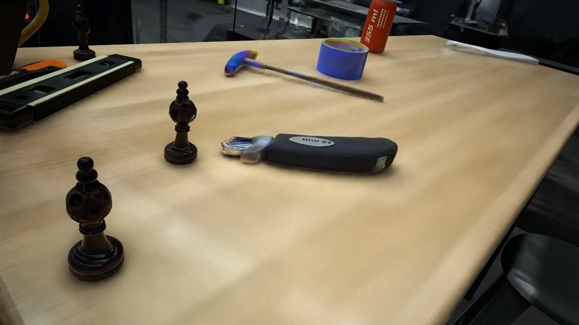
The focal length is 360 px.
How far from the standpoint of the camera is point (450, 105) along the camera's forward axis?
0.612 m

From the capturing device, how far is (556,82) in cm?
98.4

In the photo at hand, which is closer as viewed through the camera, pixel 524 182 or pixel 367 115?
pixel 524 182

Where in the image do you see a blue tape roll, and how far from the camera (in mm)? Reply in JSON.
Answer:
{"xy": [337, 58], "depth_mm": 622}

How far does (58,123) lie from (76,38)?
1.933m

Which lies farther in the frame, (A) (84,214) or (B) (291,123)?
(B) (291,123)

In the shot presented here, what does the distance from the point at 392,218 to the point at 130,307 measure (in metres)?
0.201

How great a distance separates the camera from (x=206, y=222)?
0.253 meters

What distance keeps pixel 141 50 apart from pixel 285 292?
0.508m

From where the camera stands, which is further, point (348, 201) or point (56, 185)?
point (348, 201)

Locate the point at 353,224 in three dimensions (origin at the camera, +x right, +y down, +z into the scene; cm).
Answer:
(5.0, 4.8, 28.0)

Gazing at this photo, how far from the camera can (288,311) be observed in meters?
0.201

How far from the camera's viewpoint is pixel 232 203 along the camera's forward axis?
27.7 cm

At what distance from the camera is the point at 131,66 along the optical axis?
472 mm

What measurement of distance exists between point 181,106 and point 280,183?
0.339 ft

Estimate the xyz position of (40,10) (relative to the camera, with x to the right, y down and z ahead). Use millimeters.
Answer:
(-297, -182, 432)

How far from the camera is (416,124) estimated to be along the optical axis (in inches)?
19.78

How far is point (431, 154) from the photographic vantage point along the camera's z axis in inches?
16.63

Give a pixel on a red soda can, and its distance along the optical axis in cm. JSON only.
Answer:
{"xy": [379, 33], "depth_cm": 87.0}
